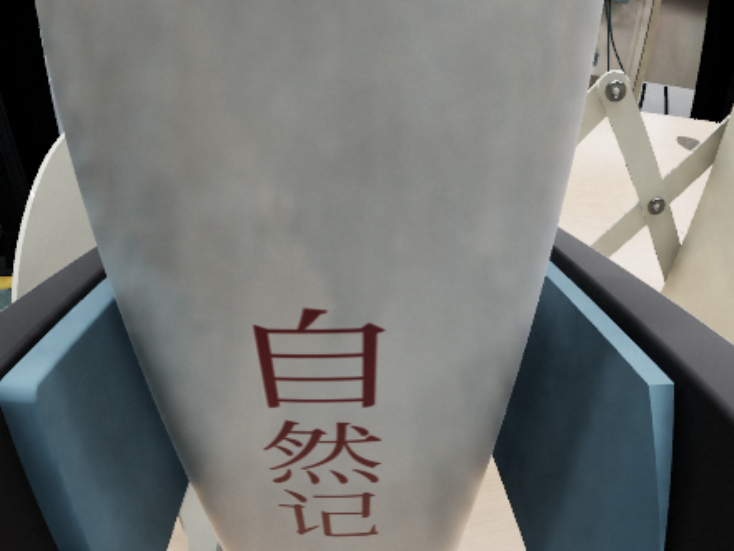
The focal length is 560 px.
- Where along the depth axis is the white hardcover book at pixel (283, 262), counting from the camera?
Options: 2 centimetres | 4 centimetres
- 4 centimetres
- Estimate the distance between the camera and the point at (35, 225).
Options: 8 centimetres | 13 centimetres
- 8 centimetres
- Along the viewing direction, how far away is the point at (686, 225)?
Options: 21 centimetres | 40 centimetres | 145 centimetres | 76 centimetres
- 40 centimetres
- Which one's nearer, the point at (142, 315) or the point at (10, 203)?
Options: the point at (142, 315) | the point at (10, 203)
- the point at (142, 315)
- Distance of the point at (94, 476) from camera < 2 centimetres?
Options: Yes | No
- No
